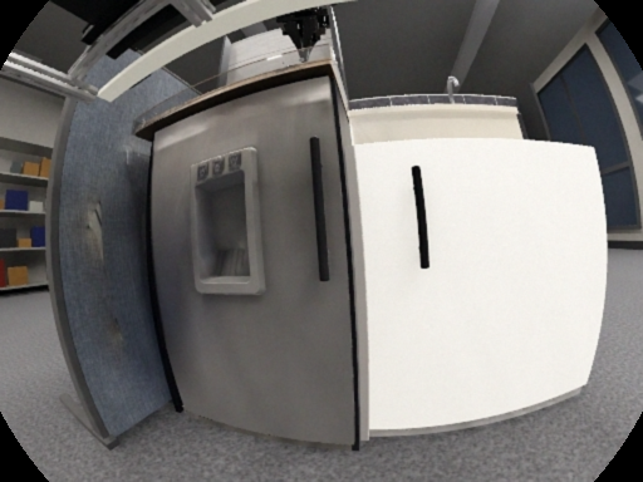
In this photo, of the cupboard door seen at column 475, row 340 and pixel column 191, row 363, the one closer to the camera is the cupboard door seen at column 475, row 340.
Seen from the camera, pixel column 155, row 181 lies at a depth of 14.6 inches.
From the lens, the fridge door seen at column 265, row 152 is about 12.6 inches away.
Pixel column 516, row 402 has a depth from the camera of 10.7 inches.
